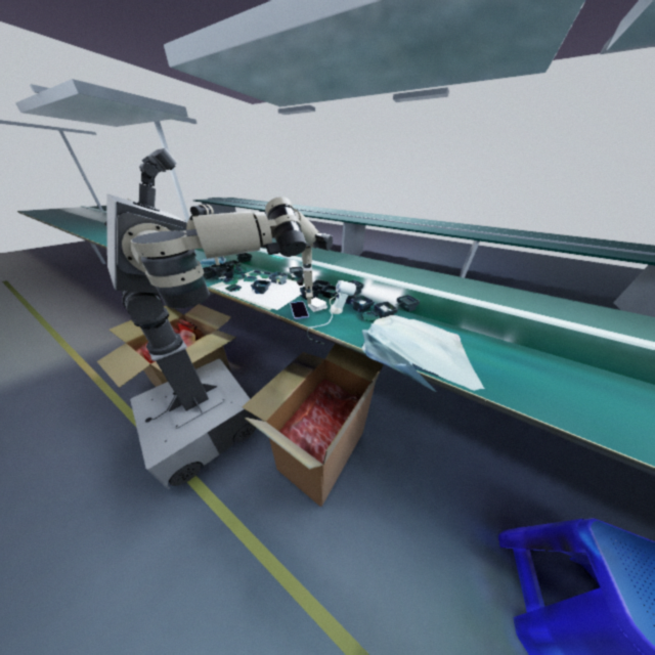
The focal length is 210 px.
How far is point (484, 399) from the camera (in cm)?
72.0
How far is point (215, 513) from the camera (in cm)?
105.3
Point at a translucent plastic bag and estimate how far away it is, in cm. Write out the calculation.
Position in the image: (433, 347)
Edges: (371, 324), (479, 380)
Size in pixels = √((479 − 371)² + (380 − 324)²) = 122 px
Actual size ≈ 43.4 cm
Distance = focal length × actual size ÷ size in pixels = 210 × 43.4 ÷ 122 = 74.7 cm
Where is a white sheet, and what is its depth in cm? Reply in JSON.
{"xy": [277, 297], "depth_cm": 125.5}
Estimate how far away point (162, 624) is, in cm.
79.1
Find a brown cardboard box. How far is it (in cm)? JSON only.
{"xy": [279, 409], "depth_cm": 100.7}
